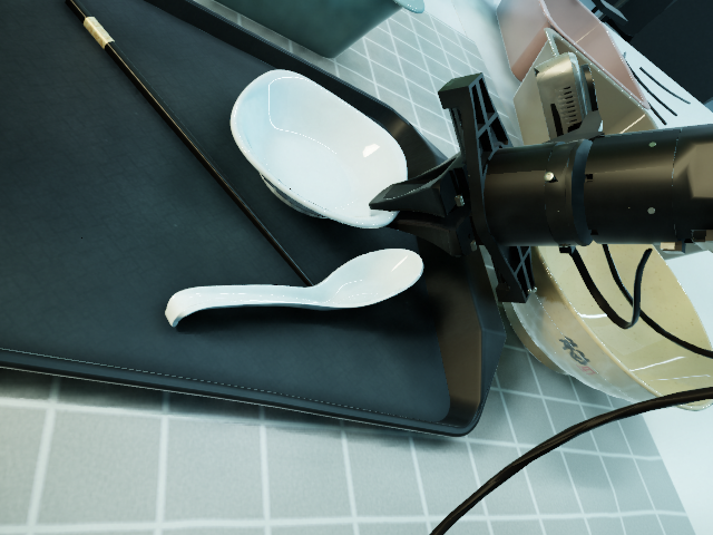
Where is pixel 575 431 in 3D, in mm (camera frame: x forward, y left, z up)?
(208, -81, -61)

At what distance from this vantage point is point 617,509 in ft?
1.336

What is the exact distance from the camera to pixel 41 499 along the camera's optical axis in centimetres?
20.6

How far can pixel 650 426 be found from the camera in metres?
0.504

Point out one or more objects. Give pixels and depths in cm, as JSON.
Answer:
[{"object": "black chopstick", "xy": [105, 38], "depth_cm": 34.4}, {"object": "small white bowl", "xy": [314, 164], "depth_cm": 40.0}, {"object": "white spoon", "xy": [373, 272], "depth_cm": 36.1}]

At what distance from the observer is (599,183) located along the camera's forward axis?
0.272 meters

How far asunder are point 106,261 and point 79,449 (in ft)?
0.292

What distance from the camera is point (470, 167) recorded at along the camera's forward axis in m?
0.308

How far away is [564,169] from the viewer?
0.285 metres

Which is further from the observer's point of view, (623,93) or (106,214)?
(623,93)

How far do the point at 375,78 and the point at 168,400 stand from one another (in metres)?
0.409

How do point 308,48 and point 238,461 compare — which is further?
point 308,48

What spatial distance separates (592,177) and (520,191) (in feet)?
0.116

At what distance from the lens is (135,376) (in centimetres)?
23.5

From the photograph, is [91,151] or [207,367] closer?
[207,367]

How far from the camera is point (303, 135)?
410 mm

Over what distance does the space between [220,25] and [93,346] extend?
28.2cm

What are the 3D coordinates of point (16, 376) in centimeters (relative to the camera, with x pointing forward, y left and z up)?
(22.4, 13.5, -4.3)
